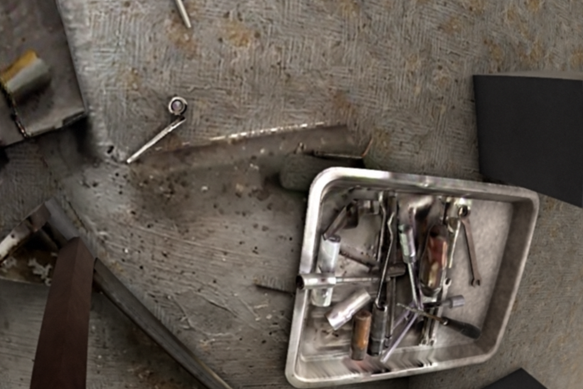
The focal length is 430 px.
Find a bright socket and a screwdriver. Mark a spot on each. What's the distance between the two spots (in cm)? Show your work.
Bright socket: pixel (356, 302), depth ≈ 54.4 cm
Screwdriver: pixel (431, 284), depth ≈ 55.3 cm
Offset in the image plane ≈ 10.9 cm
Depth offset = 55.3 - 54.4 = 0.9 cm
Distance = √(offset in the image plane² + depth offset²) = √(10.9² + 0.9²) = 10.9 cm
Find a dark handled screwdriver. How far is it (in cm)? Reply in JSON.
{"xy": [461, 327], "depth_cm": 61.3}
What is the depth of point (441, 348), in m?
0.641
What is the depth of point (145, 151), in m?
0.438
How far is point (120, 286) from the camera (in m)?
0.469
